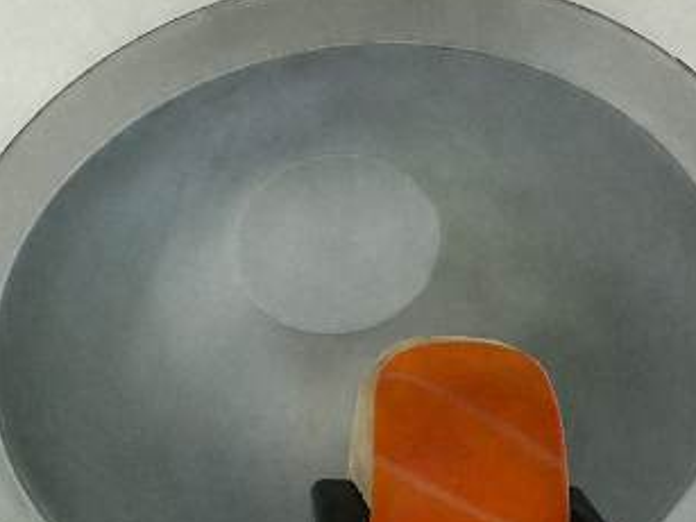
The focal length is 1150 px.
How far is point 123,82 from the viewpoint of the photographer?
18.9 cm

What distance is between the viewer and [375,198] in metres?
0.272

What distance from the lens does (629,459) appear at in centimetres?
25.9

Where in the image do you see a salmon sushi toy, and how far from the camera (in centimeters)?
(452, 475), 14.7 centimeters

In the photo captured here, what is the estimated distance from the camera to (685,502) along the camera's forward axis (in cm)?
24.3

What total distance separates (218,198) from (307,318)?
41 mm

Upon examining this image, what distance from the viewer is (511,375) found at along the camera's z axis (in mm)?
154

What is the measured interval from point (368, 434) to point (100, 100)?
0.075 m

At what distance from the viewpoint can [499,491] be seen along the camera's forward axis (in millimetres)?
149

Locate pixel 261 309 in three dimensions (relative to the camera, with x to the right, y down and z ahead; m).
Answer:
(-0.021, 0.012, 0.284)

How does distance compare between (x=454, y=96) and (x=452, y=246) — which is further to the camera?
(x=452, y=246)

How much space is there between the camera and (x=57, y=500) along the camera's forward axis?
0.793 feet

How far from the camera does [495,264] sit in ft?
0.908

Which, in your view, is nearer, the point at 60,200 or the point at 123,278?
the point at 60,200

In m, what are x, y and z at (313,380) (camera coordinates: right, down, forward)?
(-0.009, 0.030, 0.290)

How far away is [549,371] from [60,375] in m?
0.114

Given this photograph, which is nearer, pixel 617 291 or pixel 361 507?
pixel 361 507

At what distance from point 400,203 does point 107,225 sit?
6.9 cm
